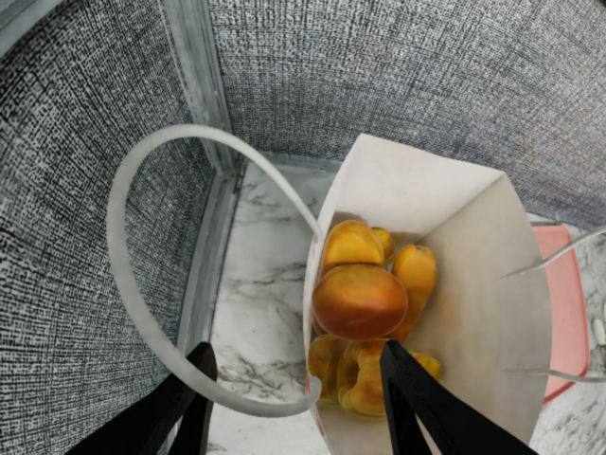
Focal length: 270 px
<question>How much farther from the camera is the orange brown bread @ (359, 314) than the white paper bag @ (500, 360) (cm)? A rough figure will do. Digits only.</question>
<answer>7</answer>
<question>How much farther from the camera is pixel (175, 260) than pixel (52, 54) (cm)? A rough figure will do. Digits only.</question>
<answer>28</answer>
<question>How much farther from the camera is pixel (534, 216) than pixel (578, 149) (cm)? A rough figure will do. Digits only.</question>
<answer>15</answer>
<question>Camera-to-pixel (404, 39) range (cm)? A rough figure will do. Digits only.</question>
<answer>26</answer>
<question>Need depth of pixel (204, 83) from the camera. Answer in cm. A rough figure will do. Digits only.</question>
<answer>28</answer>
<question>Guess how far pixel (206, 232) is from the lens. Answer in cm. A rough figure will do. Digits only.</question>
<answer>45</answer>
